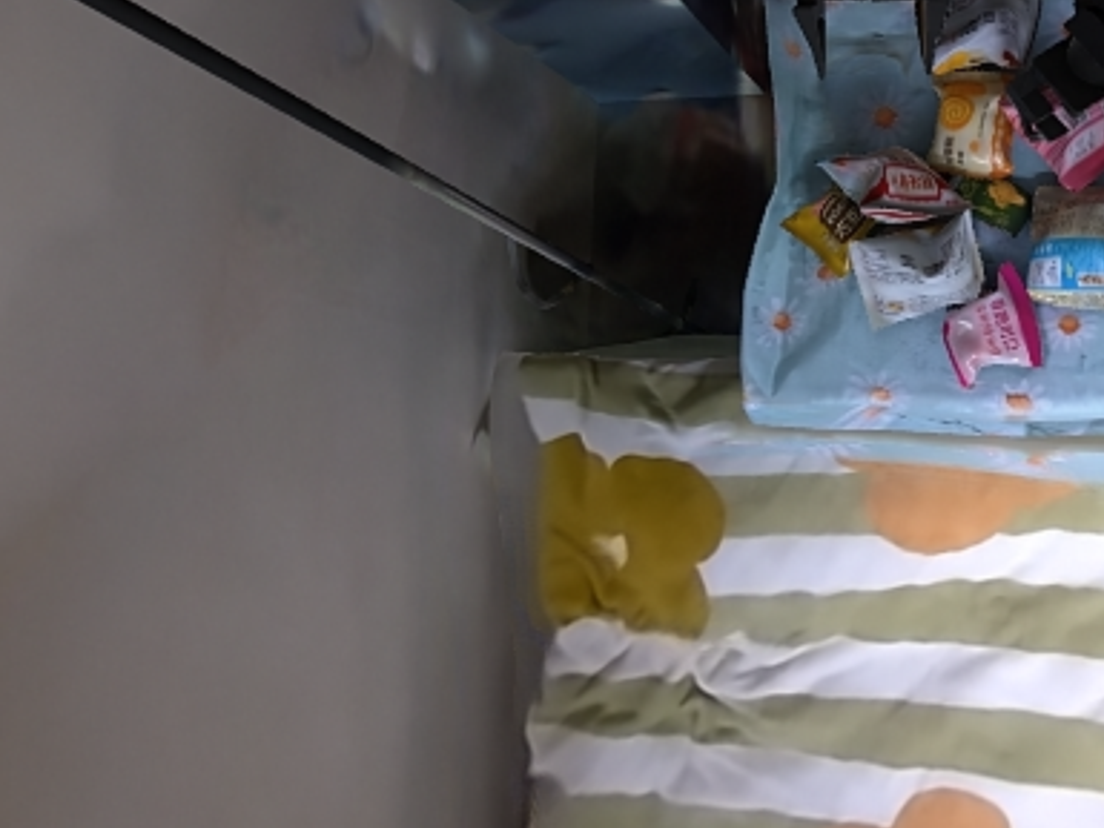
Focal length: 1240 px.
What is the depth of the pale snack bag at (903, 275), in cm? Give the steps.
Real span ≈ 12.0 cm
Edge pixels: (860, 287), (980, 254)
Span in pixels = √((980 − 860)² + (287 − 254)²) = 124 px
Depth = focal length × real span / span in pixels = 1240 × 12.0 / 124 = 120.0 cm
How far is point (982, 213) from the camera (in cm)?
125.5
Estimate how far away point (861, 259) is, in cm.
122.8
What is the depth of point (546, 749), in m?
1.560
